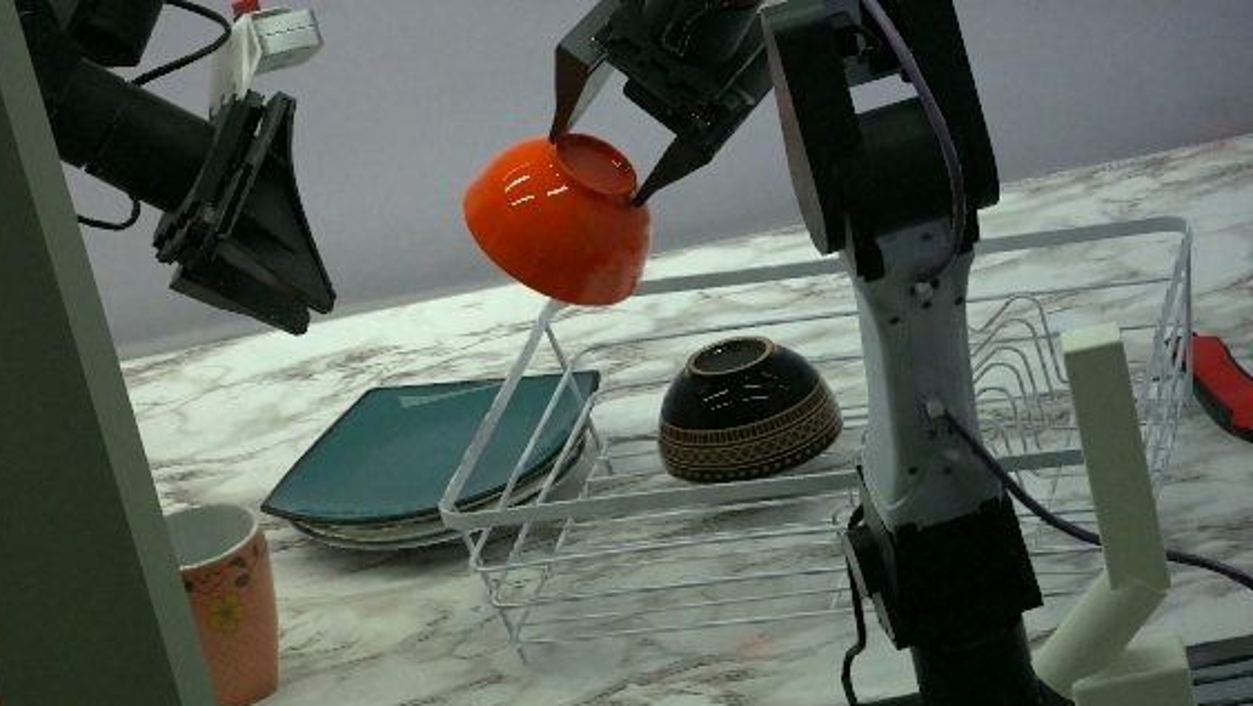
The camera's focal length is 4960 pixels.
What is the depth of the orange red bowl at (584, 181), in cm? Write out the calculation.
Real span: about 10.9 cm
Opposite edges: (501, 151), (636, 287)
Span in pixels = sqrt((636 - 501)^2 + (287 - 151)^2) = 192 px
Depth = focal length * real span / span in pixels = 4960 * 10.9 / 192 = 281.6 cm
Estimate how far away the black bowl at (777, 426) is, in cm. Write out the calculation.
Real span: about 10.7 cm
Opposite edges: (658, 417), (836, 399)
Span in pixels = sqrt((836 - 658)^2 + (417 - 399)^2) = 179 px
Depth = focal length * real span / span in pixels = 4960 * 10.7 / 179 = 296.5 cm
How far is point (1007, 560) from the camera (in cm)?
261.2
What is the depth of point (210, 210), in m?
2.75
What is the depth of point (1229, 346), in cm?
304.3
